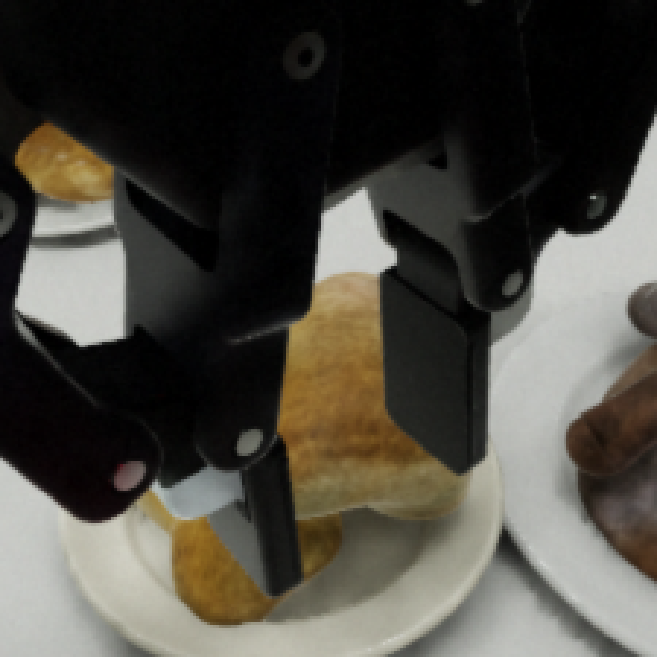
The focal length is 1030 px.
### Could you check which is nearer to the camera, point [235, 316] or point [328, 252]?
Point [235, 316]

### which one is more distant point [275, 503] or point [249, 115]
Point [275, 503]

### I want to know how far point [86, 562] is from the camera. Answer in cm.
Around 33.3 centimetres

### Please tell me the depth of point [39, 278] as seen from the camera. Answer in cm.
Around 47.2 centimetres

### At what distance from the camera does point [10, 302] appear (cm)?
Around 10.7 centimetres

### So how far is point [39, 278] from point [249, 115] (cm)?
Around 38.3 centimetres

